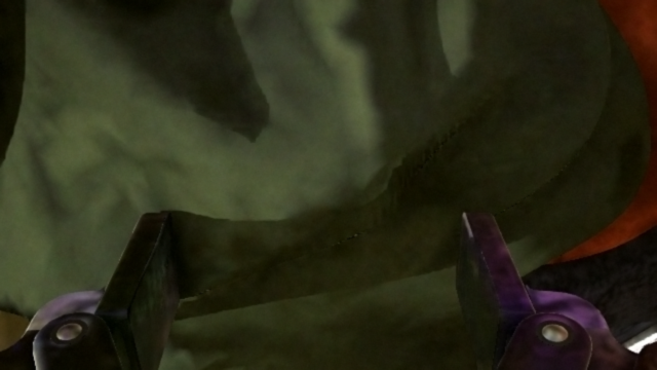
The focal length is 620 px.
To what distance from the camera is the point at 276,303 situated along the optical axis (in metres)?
0.181

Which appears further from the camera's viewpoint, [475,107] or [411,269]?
[411,269]

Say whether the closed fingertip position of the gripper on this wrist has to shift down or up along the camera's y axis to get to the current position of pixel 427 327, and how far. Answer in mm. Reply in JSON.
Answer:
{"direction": "down", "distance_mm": 38}

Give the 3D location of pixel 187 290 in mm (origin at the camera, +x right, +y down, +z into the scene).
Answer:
(-33, 25, 147)

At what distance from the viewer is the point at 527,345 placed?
99 millimetres

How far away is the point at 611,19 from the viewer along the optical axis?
19.6cm

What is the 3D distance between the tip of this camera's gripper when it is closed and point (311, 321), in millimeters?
49

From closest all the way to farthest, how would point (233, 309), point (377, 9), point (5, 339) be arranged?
point (377, 9), point (233, 309), point (5, 339)

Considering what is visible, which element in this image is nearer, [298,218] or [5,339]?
[298,218]

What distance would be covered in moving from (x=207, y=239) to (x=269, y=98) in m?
0.036

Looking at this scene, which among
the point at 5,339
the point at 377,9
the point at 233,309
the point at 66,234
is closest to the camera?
the point at 377,9

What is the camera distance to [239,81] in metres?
0.149

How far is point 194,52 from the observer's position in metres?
0.149

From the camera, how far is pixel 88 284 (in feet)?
0.506

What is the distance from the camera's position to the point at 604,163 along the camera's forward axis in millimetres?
181

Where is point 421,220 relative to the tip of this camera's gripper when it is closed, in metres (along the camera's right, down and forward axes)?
(0.028, -0.002, 0.013)

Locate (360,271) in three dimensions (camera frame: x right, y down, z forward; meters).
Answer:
(0.009, 0.025, 0.180)

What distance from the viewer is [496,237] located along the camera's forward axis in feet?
0.429

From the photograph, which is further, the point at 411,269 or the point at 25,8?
the point at 411,269

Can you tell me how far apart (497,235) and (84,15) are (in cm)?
10.3

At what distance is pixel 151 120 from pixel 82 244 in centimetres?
3.9

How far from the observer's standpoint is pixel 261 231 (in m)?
0.140

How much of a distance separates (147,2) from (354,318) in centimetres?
11.1

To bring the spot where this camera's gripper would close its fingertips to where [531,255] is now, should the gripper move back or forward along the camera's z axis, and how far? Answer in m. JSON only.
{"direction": "forward", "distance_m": 0.036}

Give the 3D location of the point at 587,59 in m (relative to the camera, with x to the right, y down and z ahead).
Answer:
(0.065, -0.031, 0.156)
